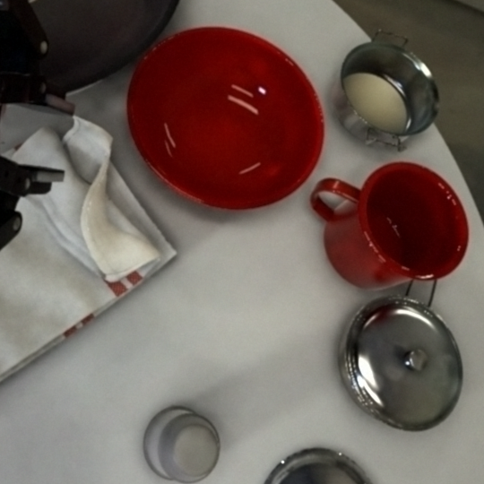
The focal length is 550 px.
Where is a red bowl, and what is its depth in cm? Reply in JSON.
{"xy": [191, 85], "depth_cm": 48.5}
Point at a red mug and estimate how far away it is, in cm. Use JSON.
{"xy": [410, 200], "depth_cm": 45.8}
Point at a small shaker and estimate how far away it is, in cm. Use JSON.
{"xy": [176, 432], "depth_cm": 32.8}
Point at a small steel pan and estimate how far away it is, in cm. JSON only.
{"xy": [346, 332], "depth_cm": 43.1}
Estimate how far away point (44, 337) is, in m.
0.378
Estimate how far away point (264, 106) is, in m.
0.493
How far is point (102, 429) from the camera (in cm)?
37.8
